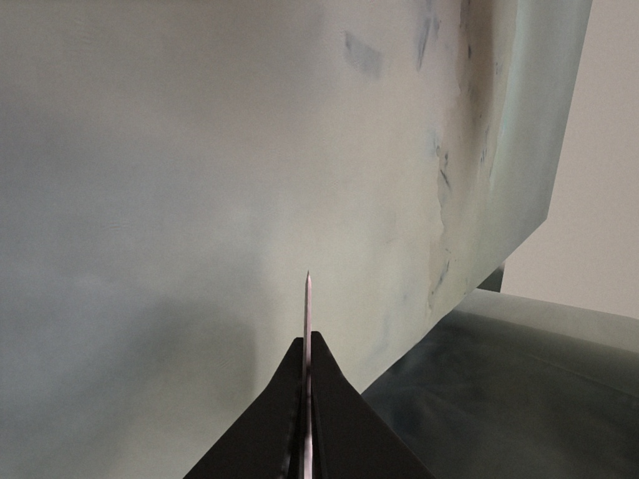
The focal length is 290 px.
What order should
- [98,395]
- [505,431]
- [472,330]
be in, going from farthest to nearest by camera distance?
[472,330] → [505,431] → [98,395]

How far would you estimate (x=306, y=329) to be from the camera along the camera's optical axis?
88 millimetres

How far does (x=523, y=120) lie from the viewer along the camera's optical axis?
64.6cm

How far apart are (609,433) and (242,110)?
1.717 feet

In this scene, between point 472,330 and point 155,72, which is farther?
point 472,330

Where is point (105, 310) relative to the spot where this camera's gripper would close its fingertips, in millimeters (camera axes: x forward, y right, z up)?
(11, -84, 11)

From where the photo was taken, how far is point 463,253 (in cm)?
48.8

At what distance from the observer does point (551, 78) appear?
80.4 centimetres

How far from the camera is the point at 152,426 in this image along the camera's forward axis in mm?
144

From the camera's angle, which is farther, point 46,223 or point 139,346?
point 139,346

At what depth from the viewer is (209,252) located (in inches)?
5.86

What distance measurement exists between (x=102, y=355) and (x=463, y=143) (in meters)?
0.443

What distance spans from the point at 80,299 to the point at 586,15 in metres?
1.768

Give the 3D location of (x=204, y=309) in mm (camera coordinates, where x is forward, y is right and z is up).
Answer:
(153, -61, -37)

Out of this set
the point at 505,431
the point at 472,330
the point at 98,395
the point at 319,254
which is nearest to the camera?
the point at 98,395

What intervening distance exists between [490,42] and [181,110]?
468 mm

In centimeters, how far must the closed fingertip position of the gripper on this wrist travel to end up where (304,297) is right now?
10.3

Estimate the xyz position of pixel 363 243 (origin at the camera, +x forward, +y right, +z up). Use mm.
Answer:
(256, 39, -4)

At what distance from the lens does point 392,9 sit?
22.6cm

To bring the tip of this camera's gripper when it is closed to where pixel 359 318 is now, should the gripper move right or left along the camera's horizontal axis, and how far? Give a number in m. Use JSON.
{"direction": "right", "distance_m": 0.043}

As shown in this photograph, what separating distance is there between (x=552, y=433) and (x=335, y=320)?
0.334 meters

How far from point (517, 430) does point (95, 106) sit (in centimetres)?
50.5

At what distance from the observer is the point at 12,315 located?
0.326 ft

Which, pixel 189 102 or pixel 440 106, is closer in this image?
pixel 189 102

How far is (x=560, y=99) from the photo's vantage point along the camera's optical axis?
1.006m

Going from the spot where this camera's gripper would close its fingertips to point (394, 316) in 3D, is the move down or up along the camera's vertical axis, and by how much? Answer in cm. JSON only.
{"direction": "down", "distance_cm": 4.7}

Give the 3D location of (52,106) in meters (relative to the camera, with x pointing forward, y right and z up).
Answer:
(0.098, -0.091, 0.045)
